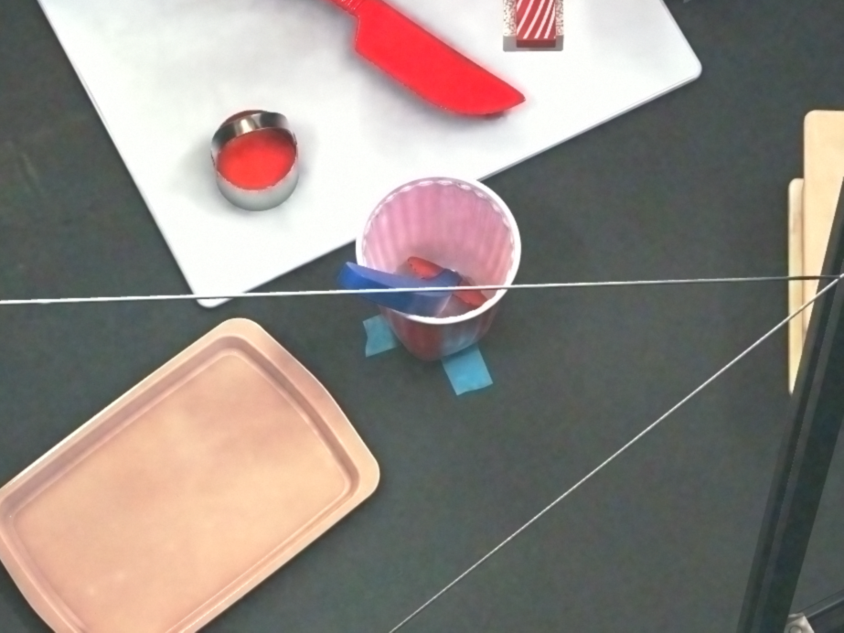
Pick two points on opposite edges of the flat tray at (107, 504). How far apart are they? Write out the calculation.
Physical size: about 22.7 cm
Edges: (33, 609), (325, 388)
Apparent size = sqrt((325 - 33)^2 + (609 - 388)^2) = 366 px
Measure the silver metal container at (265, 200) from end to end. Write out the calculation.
Physical size: about 6.4 cm
Edges: (255, 109), (255, 211)
Apparent size = 211 - 109 = 102 px
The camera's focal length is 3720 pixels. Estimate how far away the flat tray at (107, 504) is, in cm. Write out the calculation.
Distance from the camera = focal length * physical size / apparent size = 3720 * 22.7 / 366 = 230.7 cm
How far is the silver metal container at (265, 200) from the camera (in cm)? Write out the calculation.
Distance from the camera = focal length * physical size / apparent size = 3720 * 6.4 / 102 = 233.4 cm
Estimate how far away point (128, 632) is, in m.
2.27
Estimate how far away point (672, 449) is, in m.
2.31
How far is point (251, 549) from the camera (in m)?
2.28
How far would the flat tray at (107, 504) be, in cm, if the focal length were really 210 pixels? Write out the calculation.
Distance from the camera = focal length * physical size / apparent size = 210 * 22.7 / 366 = 13.0 cm
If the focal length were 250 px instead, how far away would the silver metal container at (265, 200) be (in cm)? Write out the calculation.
Distance from the camera = focal length * physical size / apparent size = 250 * 6.4 / 102 = 15.7 cm
